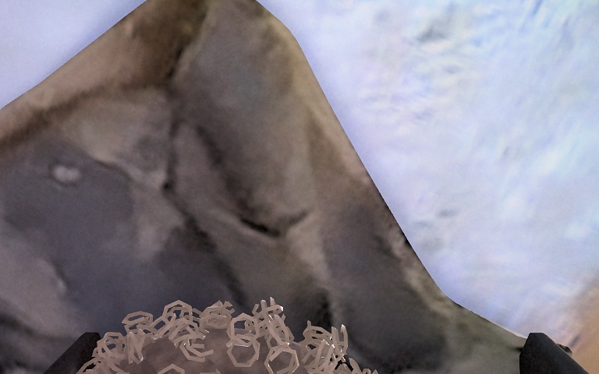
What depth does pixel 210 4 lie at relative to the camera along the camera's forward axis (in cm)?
9.8

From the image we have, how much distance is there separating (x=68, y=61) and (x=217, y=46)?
0.104ft

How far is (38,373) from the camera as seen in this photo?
0.389 feet

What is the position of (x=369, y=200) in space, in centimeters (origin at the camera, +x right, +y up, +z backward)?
(1.5, -0.3, -11.2)

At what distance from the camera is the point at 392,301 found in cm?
11.9

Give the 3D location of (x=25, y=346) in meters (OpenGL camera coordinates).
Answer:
(-0.064, -0.037, -0.120)

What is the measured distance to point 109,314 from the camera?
0.396 feet

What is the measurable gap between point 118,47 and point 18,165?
1.44 inches

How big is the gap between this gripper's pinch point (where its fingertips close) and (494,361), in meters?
0.043

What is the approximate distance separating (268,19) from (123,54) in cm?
2.9

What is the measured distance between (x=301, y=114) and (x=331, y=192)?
0.018m

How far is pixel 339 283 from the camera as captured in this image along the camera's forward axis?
115mm

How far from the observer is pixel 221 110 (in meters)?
0.103

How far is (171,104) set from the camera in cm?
10.1

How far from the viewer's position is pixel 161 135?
10.3cm

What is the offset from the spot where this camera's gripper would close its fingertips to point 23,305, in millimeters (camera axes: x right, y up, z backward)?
(-69, 10, -1)

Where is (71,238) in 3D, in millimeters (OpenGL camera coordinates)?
(-52, -12, -117)

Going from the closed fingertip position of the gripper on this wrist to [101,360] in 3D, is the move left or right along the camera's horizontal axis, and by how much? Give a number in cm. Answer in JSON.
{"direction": "left", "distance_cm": 4.4}

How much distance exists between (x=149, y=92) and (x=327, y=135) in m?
0.036

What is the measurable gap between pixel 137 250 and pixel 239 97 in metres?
0.043

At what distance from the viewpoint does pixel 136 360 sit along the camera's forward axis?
0.325 feet
